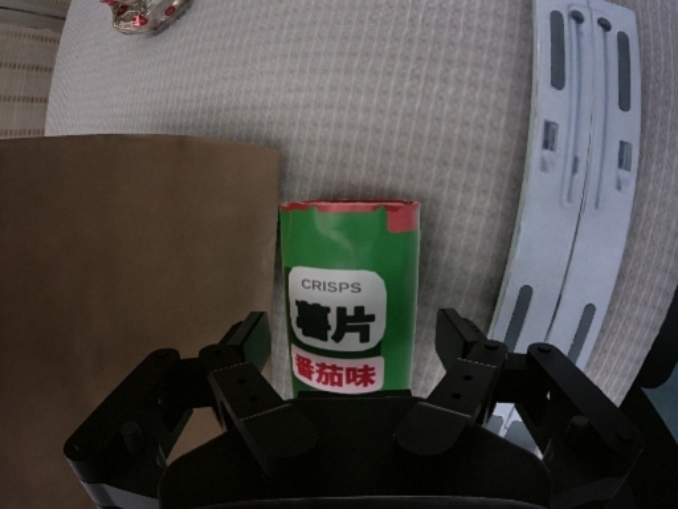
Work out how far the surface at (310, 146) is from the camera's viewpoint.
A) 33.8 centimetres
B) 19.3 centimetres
B
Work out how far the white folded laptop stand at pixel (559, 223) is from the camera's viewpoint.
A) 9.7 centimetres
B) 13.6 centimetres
B
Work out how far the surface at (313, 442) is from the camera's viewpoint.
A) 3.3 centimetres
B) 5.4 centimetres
B
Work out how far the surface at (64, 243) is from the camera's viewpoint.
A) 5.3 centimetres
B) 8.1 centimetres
B
